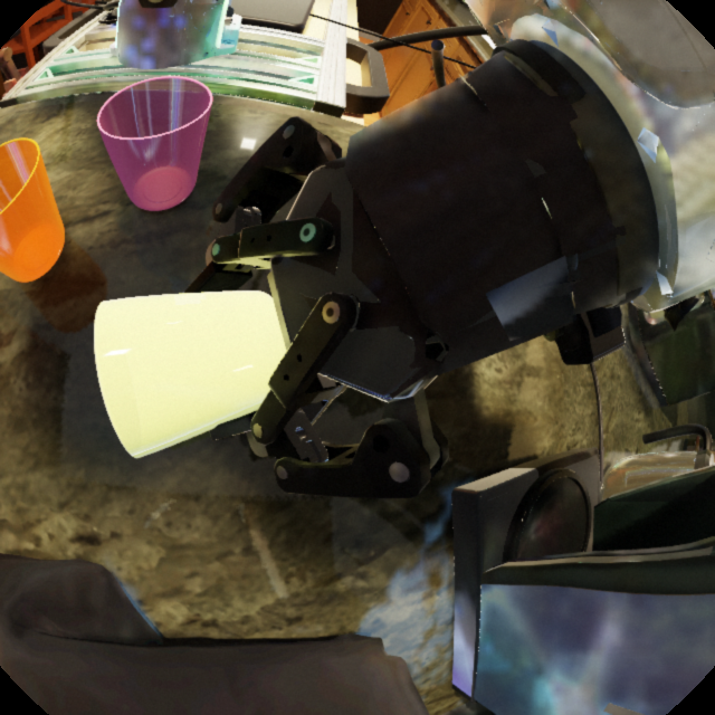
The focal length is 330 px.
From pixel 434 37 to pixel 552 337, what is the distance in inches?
23.76

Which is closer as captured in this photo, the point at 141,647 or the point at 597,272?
the point at 597,272

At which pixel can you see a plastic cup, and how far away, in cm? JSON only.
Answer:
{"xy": [132, 120], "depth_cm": 15.0}

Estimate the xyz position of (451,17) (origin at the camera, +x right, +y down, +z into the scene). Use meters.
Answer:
(0.417, -1.502, 0.824)

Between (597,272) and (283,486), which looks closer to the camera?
(597,272)

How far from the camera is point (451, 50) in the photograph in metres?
0.885

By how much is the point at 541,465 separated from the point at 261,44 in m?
0.689

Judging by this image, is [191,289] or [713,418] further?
[713,418]

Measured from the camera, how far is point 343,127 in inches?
11.66

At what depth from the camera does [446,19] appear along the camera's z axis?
933 mm

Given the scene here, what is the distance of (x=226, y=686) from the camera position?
98 millimetres

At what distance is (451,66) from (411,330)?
4.782ft

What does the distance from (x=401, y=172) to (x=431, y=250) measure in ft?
0.056

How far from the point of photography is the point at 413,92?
1.219 meters

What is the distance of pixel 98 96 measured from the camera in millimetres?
192

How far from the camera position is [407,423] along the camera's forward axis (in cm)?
9.4

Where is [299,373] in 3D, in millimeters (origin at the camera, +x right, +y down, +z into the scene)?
(-18, 5, 99)

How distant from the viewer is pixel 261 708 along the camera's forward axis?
100 millimetres
